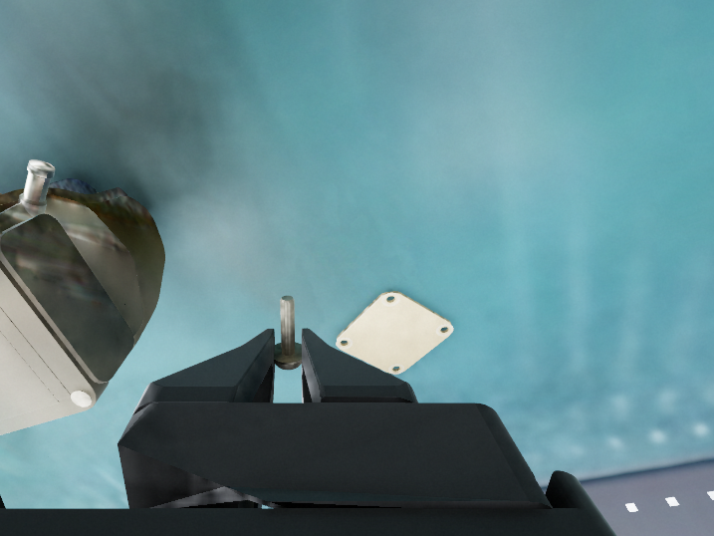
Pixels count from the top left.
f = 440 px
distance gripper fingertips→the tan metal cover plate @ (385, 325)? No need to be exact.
Around 18 cm, I'd say.
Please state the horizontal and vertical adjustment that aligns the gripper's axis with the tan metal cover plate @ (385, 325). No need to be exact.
Move the gripper 7 cm to the right and 8 cm down.
